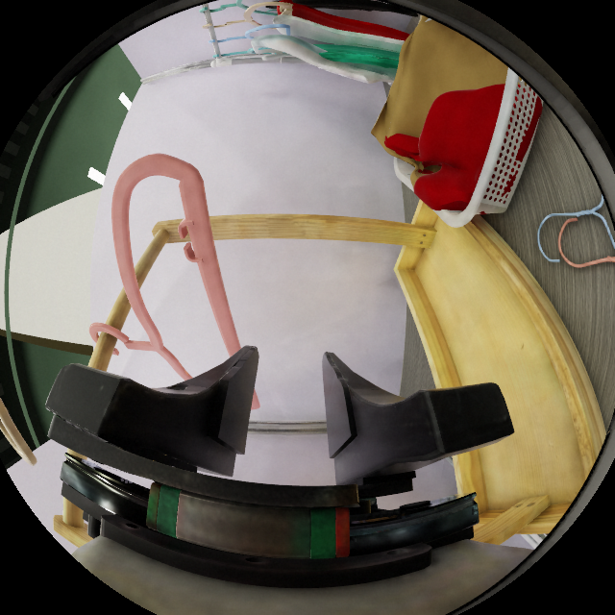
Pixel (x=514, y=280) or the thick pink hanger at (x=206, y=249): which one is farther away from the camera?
Pixel (x=514, y=280).
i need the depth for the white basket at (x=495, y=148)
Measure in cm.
~14.8 cm.
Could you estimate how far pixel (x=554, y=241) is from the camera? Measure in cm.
~16.3 cm.
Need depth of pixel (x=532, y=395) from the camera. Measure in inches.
~7.5 in.
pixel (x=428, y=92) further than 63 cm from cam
No.
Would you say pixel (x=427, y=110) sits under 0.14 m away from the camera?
No.
